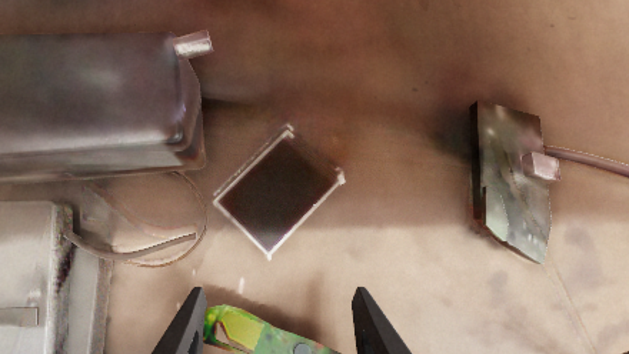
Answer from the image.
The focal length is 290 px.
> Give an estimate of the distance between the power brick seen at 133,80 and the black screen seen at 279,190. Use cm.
about 8.5 centimetres
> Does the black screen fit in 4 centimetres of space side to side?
no
